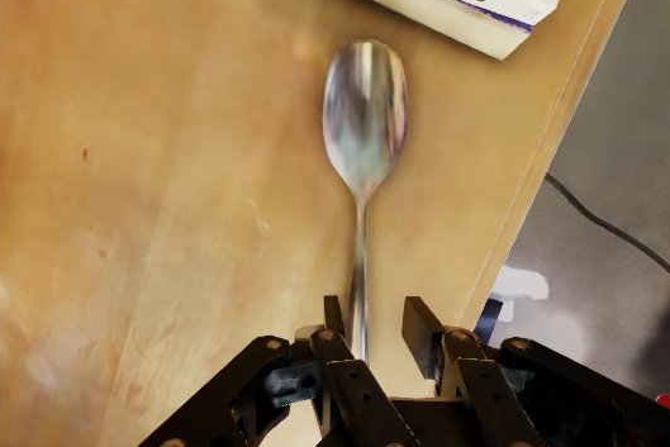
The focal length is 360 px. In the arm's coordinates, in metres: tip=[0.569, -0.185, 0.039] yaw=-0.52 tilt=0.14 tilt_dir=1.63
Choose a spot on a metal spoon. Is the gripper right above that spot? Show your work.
Metal spoon: at (378, 133)
Spot straight below the gripper: (366, 305)
Offset right in the image ≈ 0.002 m
Offset up in the image ≈ 0.085 m
Image right, in the arm's axes = (cos(yaw), sin(yaw)) = (cos(-0.52), sin(-0.52)) = (0.868, -0.497)
Image up, in the arm's axes = (-sin(yaw), cos(yaw)) = (0.497, 0.868)
Move = offset right · image right + offset up · image up = 0.002 · (0.868, -0.497) + 0.085 · (0.497, 0.868) = (0.044, 0.073) m
New position = tip + move = (0.569, -0.185) + (0.044, 0.073) = (0.613, -0.112) m
Distance to move = √(0.044² + 0.073²) = 0.085 m
Lined up (within 0.02 m)? 0.085 ≥ 0.02, so no
